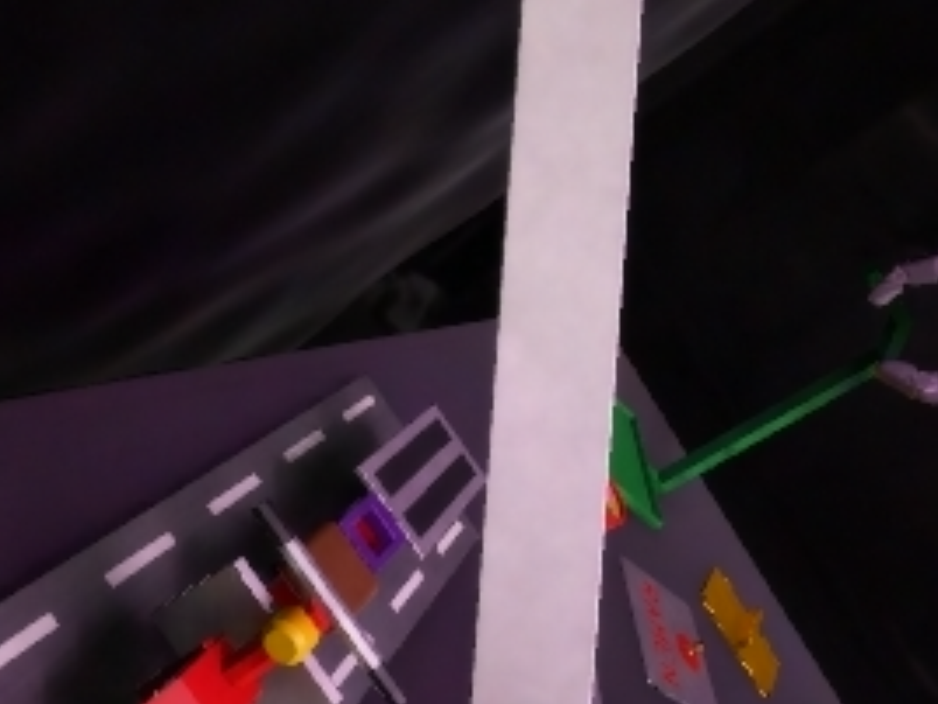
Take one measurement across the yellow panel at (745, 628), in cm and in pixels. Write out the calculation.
True size ≈ 10.4 cm
Edges: (710, 573), (776, 676)
Size in the image = √((776 − 710)² + (676 − 573)²) = 122 px
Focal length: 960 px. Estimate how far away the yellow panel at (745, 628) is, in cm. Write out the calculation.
Depth = focal length × true size ÷ size in the image = 960 × 10.4 ÷ 122 = 81.8 cm
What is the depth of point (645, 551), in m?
0.767
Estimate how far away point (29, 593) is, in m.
0.301
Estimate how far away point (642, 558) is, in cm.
75.3
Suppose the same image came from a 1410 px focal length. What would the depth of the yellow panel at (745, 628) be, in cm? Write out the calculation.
Depth = focal length × true size ÷ size in the image = 1410 × 10.4 ÷ 122 = 120.2 cm
